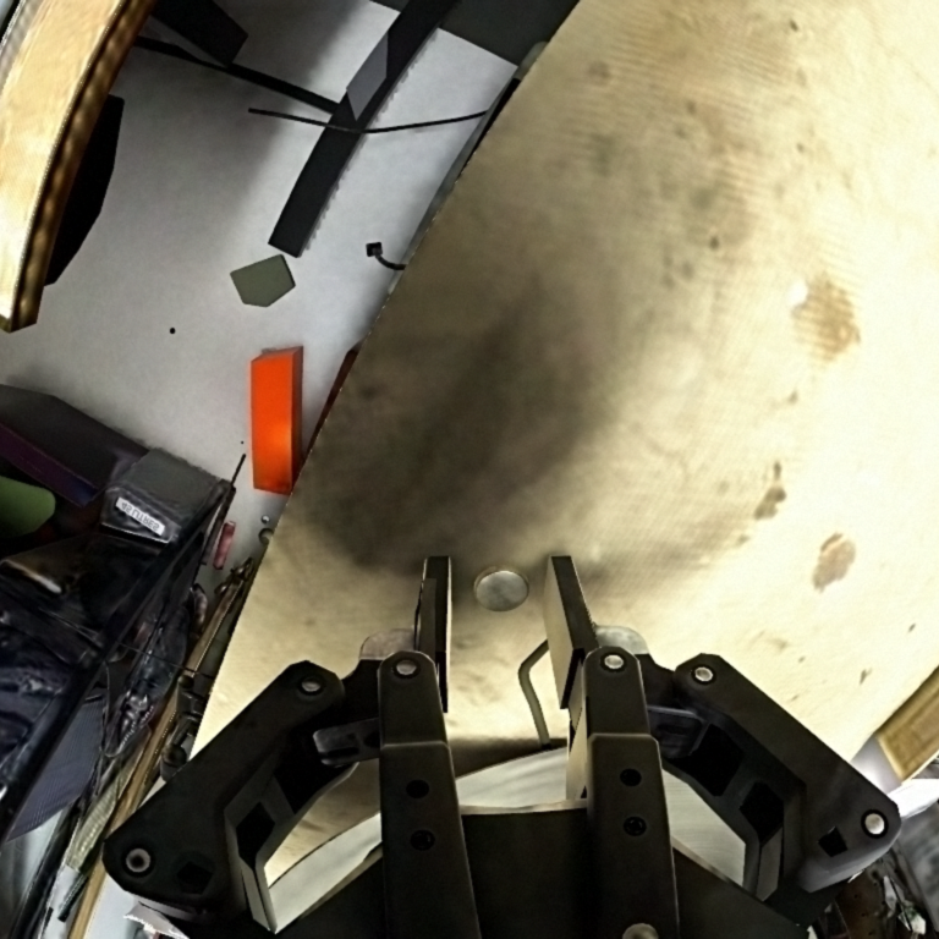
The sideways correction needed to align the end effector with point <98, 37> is eight inches left.
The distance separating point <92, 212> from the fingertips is sixteen inches.
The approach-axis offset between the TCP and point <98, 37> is five inches.
